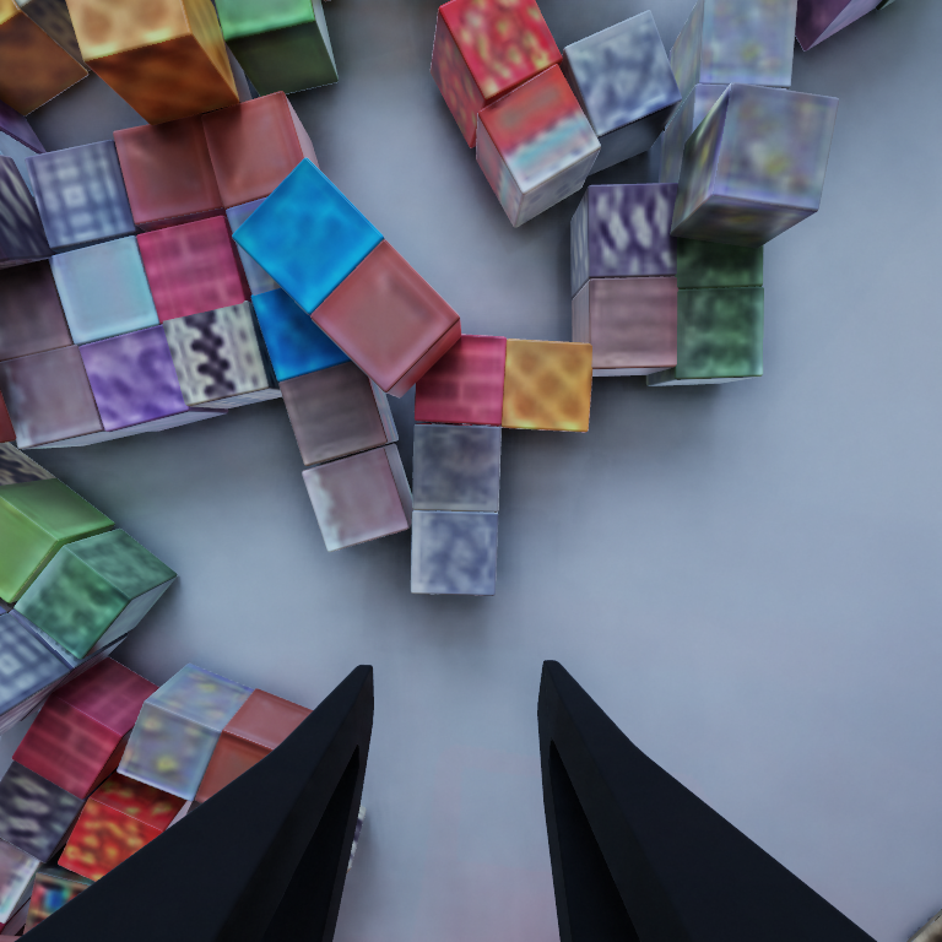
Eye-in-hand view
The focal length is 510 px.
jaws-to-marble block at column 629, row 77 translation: 3.7 cm right, then 12.0 cm up, then 5.0 cm forward
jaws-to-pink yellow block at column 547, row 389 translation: 2.0 cm right, then 5.6 cm up, then 3.2 cm forward
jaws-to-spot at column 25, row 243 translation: 8.9 cm left, then 8.6 cm up, then 3.2 cm forward
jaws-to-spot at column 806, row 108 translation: 6.3 cm right, then 10.8 cm up, then 2.6 cm forward
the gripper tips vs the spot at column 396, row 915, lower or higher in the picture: higher
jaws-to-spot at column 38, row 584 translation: 9.8 cm left, then 1.3 cm up, then 1.8 cm forward
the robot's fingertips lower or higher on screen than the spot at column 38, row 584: lower
